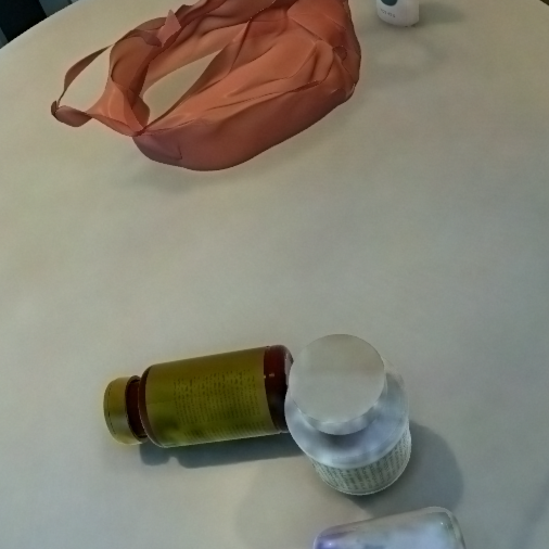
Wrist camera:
- The bottle at [153, 409] closer than the red plastic bag at [306, 68]?
- Yes.
- Identify the one closer to the camera: the surface at [166, 431] or the surface at [64, 103].
- The surface at [166, 431].
- Report the depth value at the surface at [165, 397].
- Around 29.4 centimetres.
